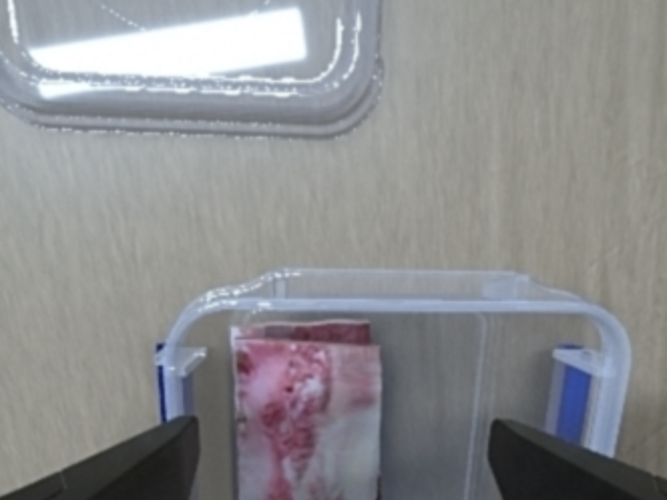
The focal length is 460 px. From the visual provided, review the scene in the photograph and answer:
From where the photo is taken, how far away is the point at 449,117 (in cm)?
19.2

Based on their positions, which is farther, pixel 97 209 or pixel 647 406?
pixel 647 406

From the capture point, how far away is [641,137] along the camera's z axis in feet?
0.65

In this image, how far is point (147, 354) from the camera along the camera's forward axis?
18.6cm

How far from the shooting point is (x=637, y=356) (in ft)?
0.67

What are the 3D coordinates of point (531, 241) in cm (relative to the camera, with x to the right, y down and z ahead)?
(8.1, 0.0, 19.7)

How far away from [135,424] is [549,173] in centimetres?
20.2

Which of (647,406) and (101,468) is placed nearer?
(101,468)

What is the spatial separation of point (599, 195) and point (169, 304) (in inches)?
7.15

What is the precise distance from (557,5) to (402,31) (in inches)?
2.29

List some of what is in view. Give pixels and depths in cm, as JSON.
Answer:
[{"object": "bacon slice", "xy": [284, 410], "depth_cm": 16.8}]

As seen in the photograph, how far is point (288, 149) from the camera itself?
0.19m

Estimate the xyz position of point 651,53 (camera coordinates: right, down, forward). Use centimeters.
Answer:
(12.1, -7.1, 19.7)

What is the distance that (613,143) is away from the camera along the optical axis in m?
0.20

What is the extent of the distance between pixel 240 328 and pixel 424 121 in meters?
0.11

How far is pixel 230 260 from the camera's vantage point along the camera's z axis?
0.19 m

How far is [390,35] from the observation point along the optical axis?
7.42 inches
